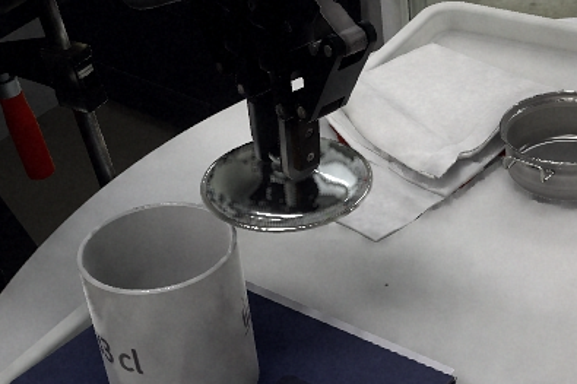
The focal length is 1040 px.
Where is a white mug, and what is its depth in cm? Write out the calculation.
Location: (140, 275)
Edges: (96, 336), (247, 298)
Size in the image = sqrt((247 - 96)**2 + (336 - 298)**2) = 156 px
Real size ~ 7.9 cm
Depth = focal length * real size / size in the image = 1040 * 7.9 / 156 = 52.7 cm
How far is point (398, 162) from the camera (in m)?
0.78
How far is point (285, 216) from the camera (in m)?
0.54
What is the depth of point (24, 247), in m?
1.85
